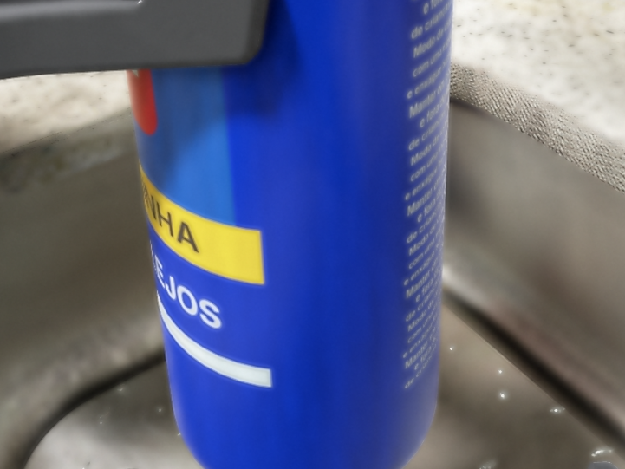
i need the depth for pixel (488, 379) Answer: Approx. 0.427 meters
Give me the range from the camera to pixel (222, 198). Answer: Approx. 0.131 meters
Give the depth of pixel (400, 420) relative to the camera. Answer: Approx. 0.174 meters
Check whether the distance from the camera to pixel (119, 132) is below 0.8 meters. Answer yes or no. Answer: Yes
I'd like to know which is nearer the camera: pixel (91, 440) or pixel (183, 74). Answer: Pixel (183, 74)
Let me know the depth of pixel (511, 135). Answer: Approx. 0.395 meters
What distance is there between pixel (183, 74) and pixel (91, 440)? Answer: Approx. 0.324 meters
